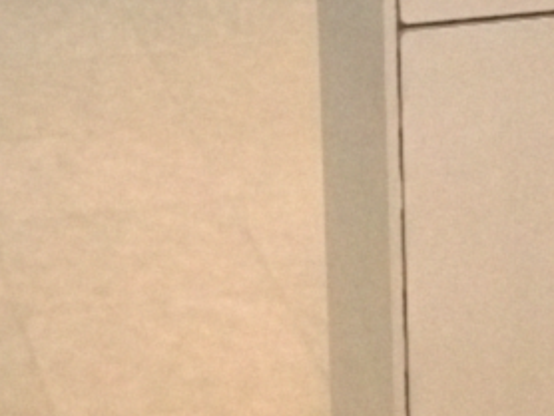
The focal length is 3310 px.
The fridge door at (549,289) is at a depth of 3.2 m.
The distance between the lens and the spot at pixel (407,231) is 3.2 m.
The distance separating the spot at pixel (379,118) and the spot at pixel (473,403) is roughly 0.3 m.
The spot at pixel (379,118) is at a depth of 3.2 m.
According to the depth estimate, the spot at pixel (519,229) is 3.2 m from the camera.
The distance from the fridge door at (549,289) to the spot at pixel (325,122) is 0.3 m.
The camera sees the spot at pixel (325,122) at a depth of 3.4 m.
